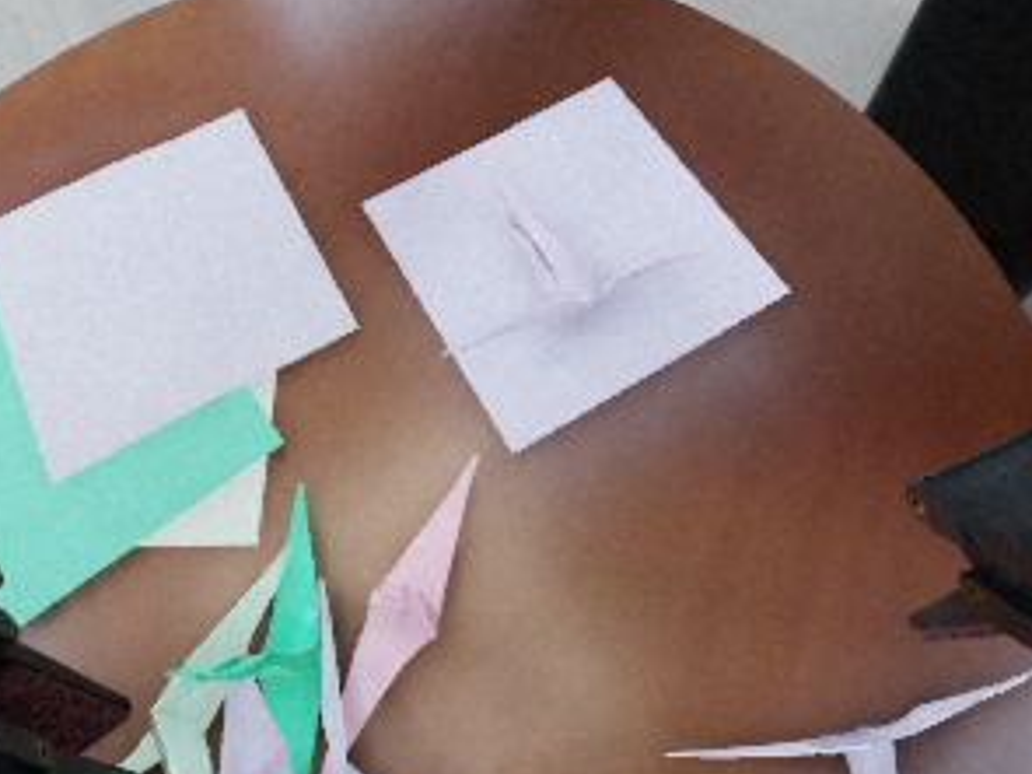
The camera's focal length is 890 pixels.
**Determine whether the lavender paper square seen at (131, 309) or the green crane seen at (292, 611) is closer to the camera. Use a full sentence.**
Of the lavender paper square seen at (131, 309) and the green crane seen at (292, 611), the lower depth value goes to the green crane.

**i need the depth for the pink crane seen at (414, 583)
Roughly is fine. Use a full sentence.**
The photo places the pink crane seen at (414, 583) at a depth of 0.35 m.

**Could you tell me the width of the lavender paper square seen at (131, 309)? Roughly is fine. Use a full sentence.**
The real width of the lavender paper square seen at (131, 309) is about 0.15 m.

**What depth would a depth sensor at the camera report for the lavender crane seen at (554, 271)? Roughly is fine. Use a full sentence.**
The distance from the camera to the lavender crane seen at (554, 271) is 0.39 m.

